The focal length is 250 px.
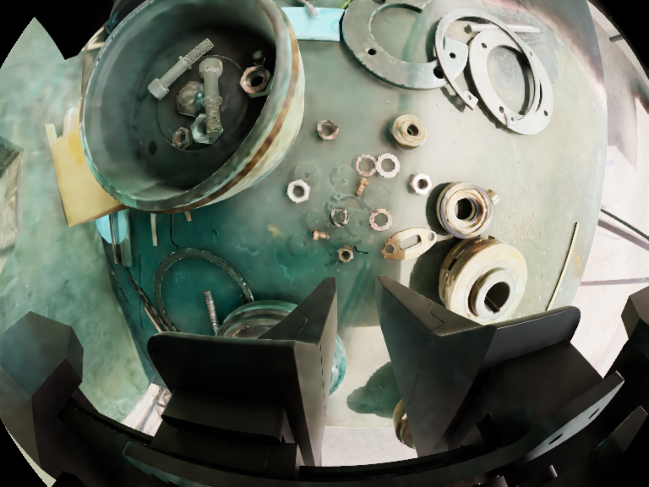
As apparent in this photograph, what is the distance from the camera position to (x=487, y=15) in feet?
0.32

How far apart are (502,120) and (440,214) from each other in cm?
8.0

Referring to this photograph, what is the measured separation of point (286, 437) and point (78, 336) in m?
0.20

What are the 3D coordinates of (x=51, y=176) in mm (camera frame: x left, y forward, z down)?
(198, 102, -49)

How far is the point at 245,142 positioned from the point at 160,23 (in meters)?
0.08

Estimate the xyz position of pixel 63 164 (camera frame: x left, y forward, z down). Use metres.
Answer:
(0.170, 0.097, -0.052)

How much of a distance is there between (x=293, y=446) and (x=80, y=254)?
0.679ft

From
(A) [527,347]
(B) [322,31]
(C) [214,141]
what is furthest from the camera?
(B) [322,31]

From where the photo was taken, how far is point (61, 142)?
0.09 m

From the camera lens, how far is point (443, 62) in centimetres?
11.3

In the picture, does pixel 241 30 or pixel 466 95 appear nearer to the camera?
pixel 241 30

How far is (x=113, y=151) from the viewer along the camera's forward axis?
81mm

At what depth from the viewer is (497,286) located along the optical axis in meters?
0.13

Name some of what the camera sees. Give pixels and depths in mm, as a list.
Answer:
- small gasket plate [408, 251]: 150 mm
- metal bolt [166, 80]: 80 mm
- thin yellow stick [556, 291]: 158 mm

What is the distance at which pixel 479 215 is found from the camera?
13.2 cm

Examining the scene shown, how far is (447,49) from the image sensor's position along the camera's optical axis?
112 millimetres

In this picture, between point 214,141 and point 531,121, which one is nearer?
point 214,141

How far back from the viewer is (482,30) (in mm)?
106
